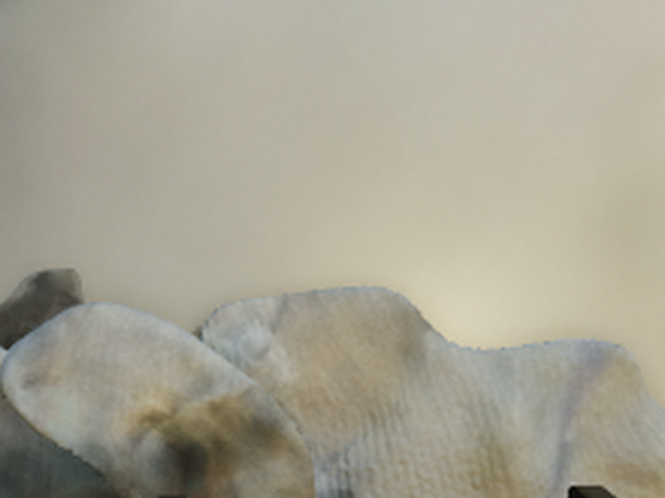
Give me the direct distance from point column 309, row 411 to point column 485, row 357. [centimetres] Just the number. 7.7
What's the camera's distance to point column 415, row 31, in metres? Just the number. 0.330
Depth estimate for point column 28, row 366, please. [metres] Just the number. 0.233
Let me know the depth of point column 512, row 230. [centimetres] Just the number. 31.0
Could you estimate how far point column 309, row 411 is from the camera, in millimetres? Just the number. 259
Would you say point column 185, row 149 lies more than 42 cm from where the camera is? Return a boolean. false
